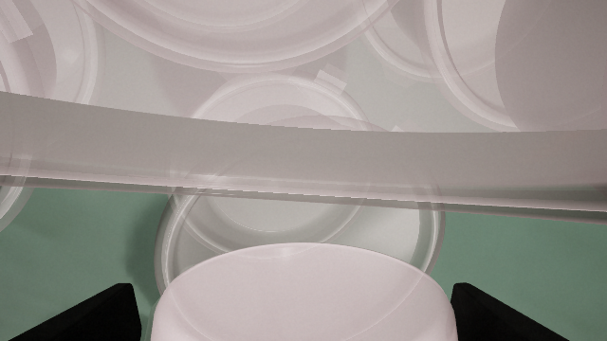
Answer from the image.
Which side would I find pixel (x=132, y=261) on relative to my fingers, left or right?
left
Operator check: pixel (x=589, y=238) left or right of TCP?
right
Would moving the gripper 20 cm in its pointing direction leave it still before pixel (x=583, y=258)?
no
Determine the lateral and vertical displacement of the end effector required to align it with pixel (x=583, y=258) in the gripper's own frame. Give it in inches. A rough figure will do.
right by 7 in; down by 4 in
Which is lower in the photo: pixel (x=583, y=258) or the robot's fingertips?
the robot's fingertips
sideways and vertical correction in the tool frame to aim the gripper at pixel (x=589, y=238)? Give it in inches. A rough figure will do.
right by 7 in; down by 3 in
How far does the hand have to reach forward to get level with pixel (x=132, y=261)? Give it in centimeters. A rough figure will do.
about 9 cm
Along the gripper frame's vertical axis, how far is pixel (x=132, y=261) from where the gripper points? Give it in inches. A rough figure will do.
down by 2 in
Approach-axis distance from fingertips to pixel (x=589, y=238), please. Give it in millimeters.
about 146 mm
